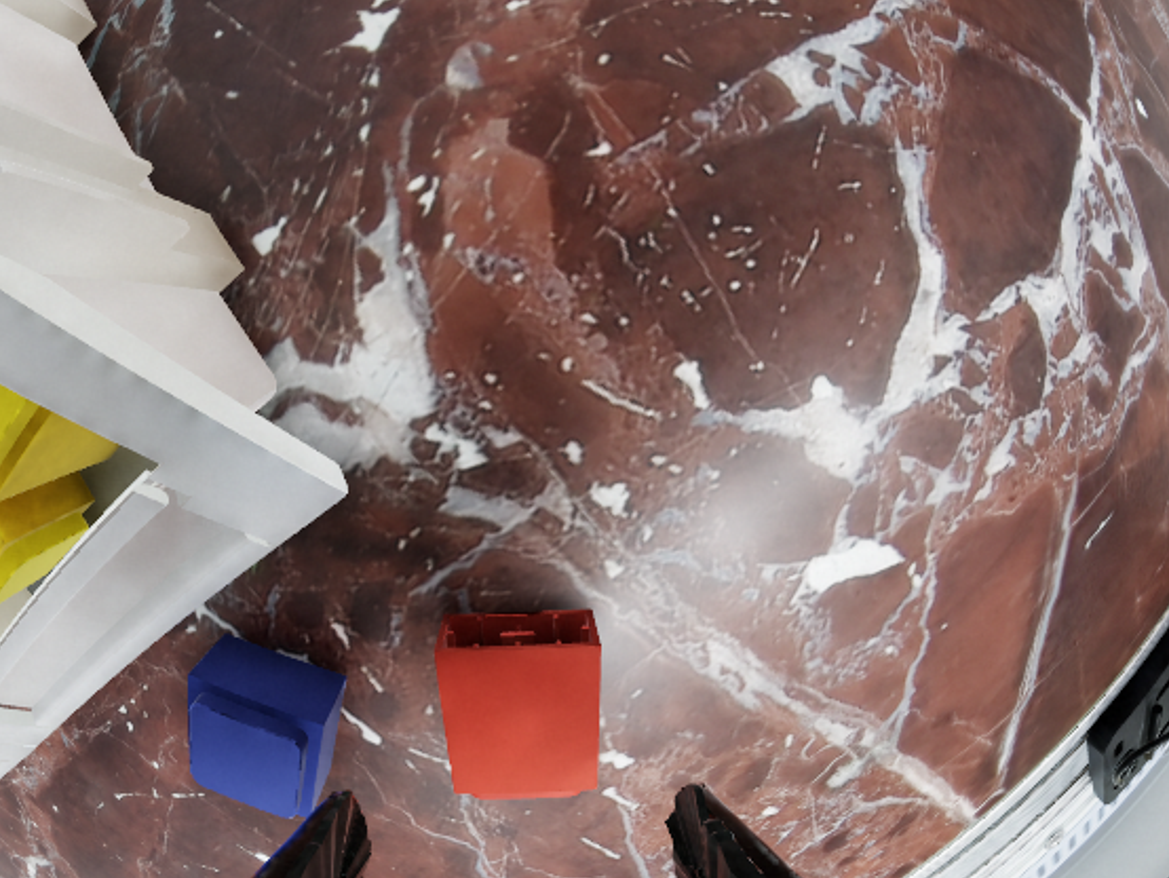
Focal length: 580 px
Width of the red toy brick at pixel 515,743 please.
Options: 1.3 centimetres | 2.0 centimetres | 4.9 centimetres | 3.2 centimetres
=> 3.2 centimetres
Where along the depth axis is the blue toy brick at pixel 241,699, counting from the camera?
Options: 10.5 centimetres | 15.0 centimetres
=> 10.5 centimetres
